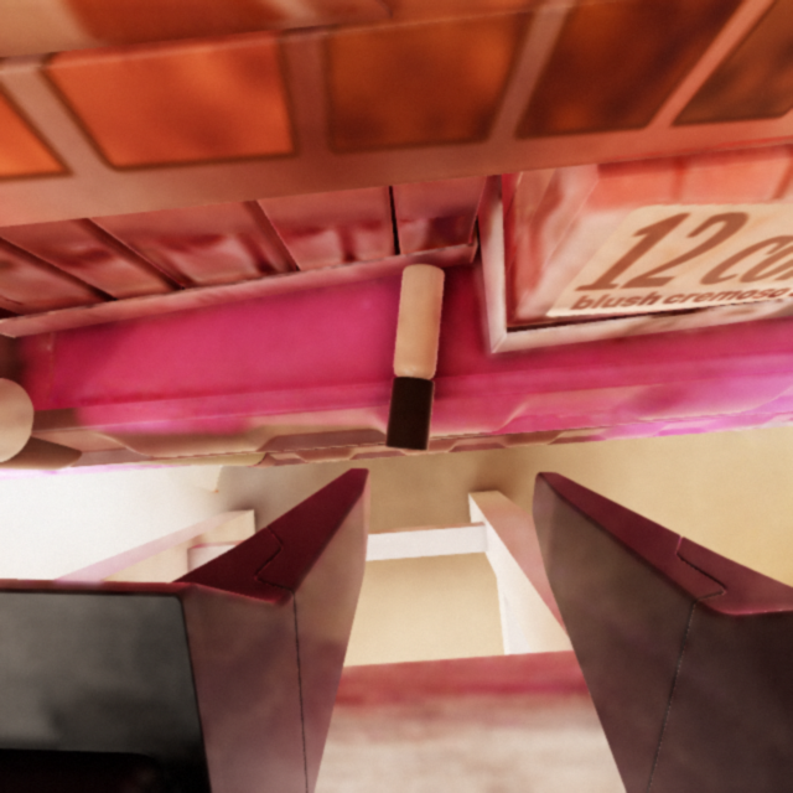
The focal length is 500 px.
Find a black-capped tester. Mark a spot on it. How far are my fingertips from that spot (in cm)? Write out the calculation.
Where the fingertips would meet: at (451, 494), depth ≈ 10.9 cm
Black-capped tester: at (424, 288), depth ≈ 16.9 cm
Ahead = object depth - fingertip depth = 16.9 - 10.9 = 6.0 cm
Right of the fingertips ≈ -0.3 cm
Down from the fingertips ≈ -5.8 cm
Straight-line distance = sqrt(ahead^2 + right^2 + down^2) = sqrt(6.0^2 + (-0.3)^2 + (-5.8)^2) = 8.4 cm
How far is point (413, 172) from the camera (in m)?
0.084
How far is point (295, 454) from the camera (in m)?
0.493
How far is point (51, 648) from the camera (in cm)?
3.6
